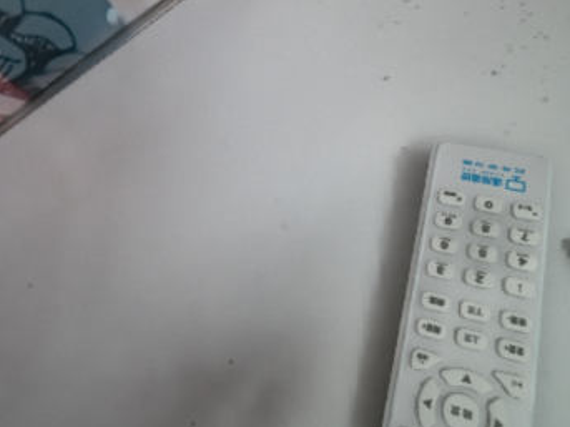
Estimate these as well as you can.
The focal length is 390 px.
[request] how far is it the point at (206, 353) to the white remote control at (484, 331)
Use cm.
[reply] 11.5 cm
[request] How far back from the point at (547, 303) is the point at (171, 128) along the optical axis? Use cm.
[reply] 5.7 cm
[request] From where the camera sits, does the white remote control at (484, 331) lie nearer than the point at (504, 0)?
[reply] Yes
